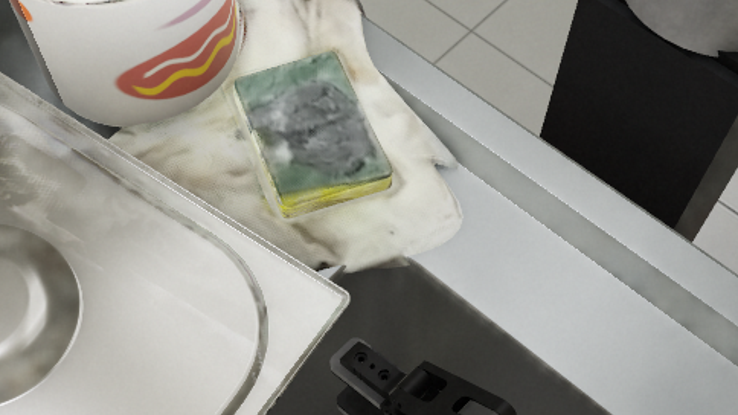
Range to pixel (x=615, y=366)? approx. 57.2 cm
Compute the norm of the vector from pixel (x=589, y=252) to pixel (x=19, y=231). approx. 33.6 cm
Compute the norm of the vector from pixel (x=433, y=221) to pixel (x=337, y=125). approx. 8.5 cm
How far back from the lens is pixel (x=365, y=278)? approx. 63.0 cm
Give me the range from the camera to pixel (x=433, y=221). approx. 61.5 cm
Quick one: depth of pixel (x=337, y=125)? approx. 62.8 cm
